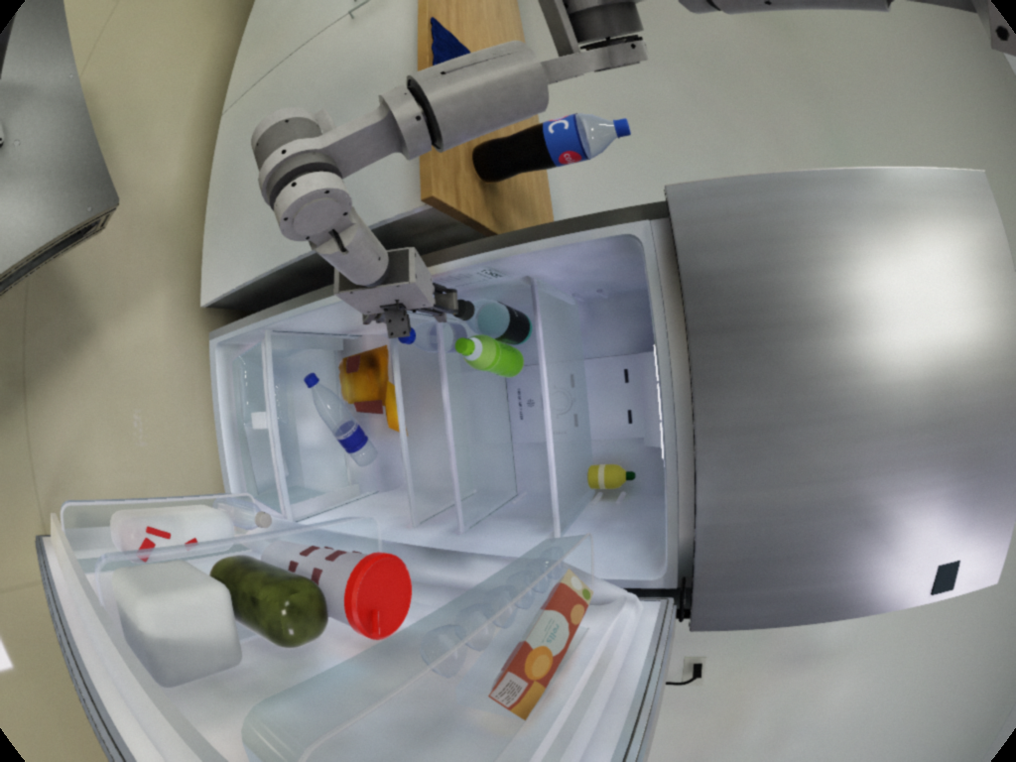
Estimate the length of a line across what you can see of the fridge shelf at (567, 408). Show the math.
Actual size ≈ 46.2 cm
Endpoints: (555, 287), (579, 515)
Size in the image = √((579 - 555)² + (515 - 287)²) = 229 px
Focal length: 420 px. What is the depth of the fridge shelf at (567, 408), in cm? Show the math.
Distance = focal length · actual size / size in the image = 420 · 46.2 / 229 = 84.7 cm
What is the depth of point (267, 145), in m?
0.249
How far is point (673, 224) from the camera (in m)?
0.440
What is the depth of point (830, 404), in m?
0.366
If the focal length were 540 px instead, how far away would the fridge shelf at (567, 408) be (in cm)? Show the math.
Distance = focal length · actual size / size in the image = 540 · 46.2 / 229 = 108.9 cm
